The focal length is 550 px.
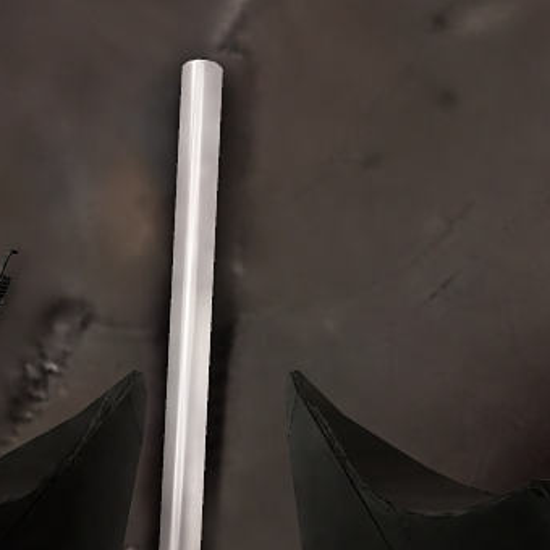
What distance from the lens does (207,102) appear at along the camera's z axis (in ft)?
0.620

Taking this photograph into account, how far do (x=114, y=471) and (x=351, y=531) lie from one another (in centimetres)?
5.6

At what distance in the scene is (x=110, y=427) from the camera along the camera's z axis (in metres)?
0.108

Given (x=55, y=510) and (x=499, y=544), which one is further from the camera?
(x=55, y=510)

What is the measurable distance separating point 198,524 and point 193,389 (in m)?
0.048

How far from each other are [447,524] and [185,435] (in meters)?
0.148

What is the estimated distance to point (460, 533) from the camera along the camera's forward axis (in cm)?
4.5

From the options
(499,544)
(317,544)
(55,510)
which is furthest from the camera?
(317,544)

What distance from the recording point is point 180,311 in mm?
186

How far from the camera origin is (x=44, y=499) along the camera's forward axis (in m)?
0.074

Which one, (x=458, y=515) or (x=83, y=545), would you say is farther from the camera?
(x=83, y=545)

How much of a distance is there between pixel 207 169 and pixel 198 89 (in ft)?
0.090

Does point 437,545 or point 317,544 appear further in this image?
point 317,544

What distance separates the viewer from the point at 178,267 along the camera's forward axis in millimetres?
188

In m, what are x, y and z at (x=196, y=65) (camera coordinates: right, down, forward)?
(-0.028, -0.073, 0.188)

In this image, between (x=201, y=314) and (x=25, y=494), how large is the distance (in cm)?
12.0

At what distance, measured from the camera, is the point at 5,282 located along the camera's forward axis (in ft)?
0.642

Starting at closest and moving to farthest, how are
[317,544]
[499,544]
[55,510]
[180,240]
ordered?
[499,544] < [55,510] < [317,544] < [180,240]

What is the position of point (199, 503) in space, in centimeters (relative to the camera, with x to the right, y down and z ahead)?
(-2.7, 8.0, 18.8)

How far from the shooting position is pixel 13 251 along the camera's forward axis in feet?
0.632

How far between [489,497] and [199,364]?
129 mm

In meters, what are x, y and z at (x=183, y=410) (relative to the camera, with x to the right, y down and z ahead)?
(-0.032, 0.046, 0.185)

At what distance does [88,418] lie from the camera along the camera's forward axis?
0.339 feet
